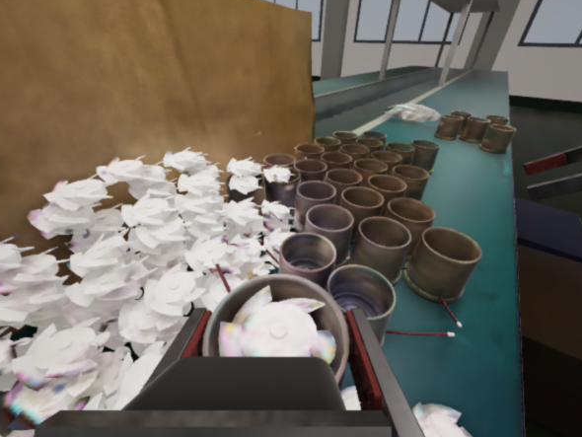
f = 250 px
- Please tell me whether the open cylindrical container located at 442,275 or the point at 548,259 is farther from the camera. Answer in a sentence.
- The point at 548,259 sits farther back.
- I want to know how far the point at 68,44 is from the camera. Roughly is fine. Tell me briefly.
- 21 cm from the camera.
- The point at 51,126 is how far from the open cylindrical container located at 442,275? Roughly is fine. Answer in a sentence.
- It's about 39 cm.
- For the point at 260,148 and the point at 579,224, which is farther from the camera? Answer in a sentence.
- The point at 579,224 is the farther one.
